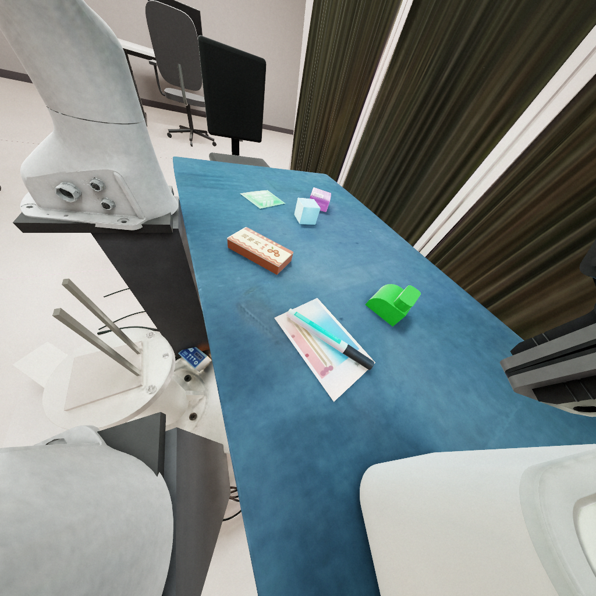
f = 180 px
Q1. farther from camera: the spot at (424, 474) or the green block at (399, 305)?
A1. the green block at (399, 305)

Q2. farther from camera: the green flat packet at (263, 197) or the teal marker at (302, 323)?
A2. the green flat packet

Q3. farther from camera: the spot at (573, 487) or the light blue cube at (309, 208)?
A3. the light blue cube at (309, 208)

